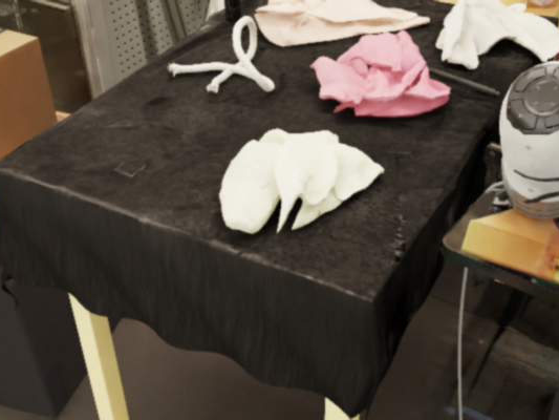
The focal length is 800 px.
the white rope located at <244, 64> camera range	1.26 meters.
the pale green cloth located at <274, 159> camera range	1.07 meters.
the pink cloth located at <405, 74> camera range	1.25 meters.
